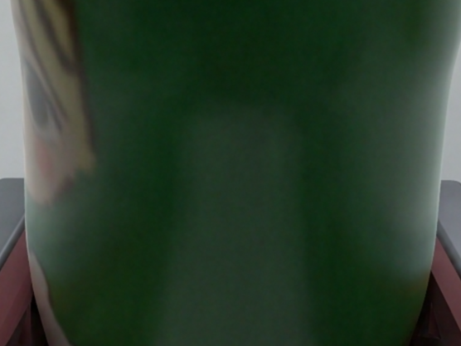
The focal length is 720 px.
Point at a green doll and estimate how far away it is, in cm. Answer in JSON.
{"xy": [247, 44], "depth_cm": 3.1}
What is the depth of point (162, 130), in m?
0.03
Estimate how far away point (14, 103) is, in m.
0.16
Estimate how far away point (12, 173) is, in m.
0.14
